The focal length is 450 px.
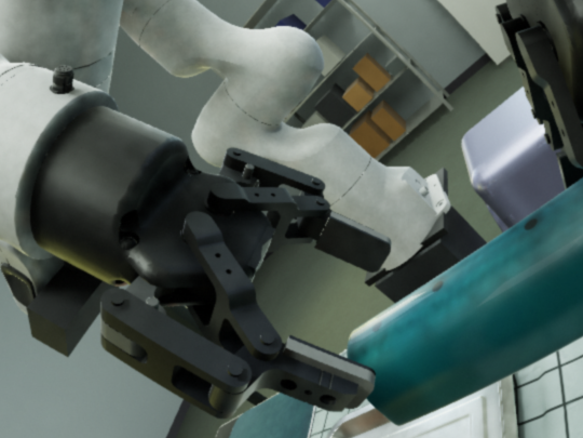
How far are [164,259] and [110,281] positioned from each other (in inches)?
1.41

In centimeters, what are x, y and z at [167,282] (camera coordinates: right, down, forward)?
(-4.8, 2.4, 16.7)

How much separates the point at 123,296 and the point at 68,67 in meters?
0.107

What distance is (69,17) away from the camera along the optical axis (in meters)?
0.221

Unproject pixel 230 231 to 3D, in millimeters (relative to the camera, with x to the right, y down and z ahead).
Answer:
(-27, 6, 197)

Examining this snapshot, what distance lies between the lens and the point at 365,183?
0.651 meters

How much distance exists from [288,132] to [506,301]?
0.567 meters

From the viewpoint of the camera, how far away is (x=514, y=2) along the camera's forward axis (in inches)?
5.25

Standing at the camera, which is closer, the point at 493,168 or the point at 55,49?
the point at 55,49

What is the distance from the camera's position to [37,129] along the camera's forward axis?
0.541ft

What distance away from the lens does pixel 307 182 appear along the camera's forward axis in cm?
25.0

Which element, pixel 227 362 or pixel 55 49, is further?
pixel 55 49

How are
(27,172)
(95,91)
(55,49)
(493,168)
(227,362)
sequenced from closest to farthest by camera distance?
1. (227,362)
2. (27,172)
3. (95,91)
4. (55,49)
5. (493,168)

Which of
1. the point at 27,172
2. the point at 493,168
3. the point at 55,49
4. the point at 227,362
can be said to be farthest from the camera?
the point at 493,168

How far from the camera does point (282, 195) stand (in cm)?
22.2

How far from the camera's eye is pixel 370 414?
0.452m

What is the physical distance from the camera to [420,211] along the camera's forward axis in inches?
26.04

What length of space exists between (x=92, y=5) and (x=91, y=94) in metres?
0.082

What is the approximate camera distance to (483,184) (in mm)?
611

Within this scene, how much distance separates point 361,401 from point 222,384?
2.35 inches

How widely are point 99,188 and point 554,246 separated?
0.174 m

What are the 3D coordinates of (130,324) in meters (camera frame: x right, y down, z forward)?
(-0.055, 0.034, 0.141)

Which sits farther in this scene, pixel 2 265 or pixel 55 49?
pixel 55 49
